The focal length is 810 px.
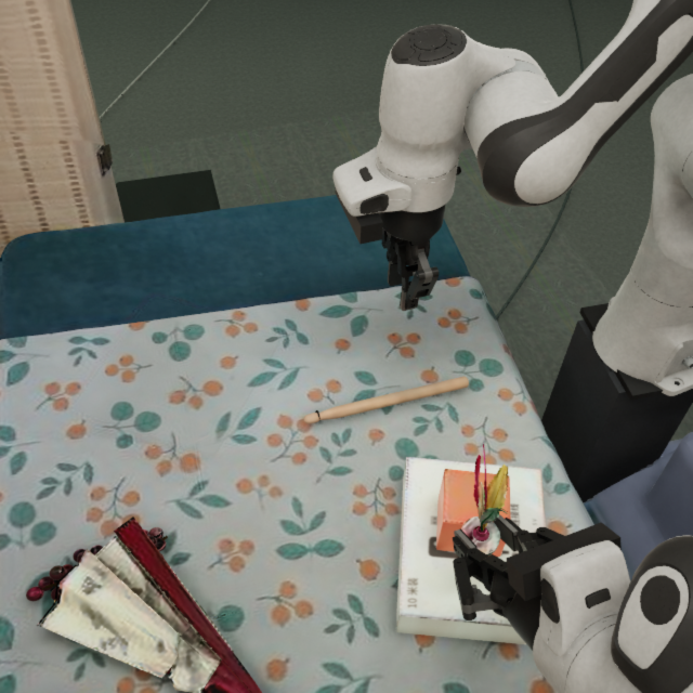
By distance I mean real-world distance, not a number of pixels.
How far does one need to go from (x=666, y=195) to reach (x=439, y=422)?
40.5cm

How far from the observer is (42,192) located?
130.1 cm

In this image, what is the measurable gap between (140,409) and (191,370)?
91mm

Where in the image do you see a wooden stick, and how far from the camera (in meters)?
(409, 393), 1.108 meters

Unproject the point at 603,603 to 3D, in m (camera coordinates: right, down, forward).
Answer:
(0.196, 0.196, 0.622)

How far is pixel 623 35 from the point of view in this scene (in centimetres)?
71.0

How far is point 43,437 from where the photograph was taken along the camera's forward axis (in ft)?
3.490

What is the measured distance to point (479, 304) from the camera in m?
1.242

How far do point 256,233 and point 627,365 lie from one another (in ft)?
2.010

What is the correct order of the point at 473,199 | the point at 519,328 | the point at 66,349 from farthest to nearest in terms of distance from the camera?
the point at 473,199
the point at 519,328
the point at 66,349

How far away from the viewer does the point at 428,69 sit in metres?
0.755

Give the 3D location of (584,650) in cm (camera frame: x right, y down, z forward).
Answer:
(17.7, 22.6, 60.5)

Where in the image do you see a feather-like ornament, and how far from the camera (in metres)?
(486, 543), 0.811 metres

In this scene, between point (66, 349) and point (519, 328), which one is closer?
point (66, 349)

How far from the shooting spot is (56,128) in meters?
1.219

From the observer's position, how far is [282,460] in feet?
3.451

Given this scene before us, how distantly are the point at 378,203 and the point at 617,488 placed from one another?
0.666 m

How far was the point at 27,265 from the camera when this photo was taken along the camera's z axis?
126.9 centimetres

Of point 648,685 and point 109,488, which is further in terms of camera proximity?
point 109,488
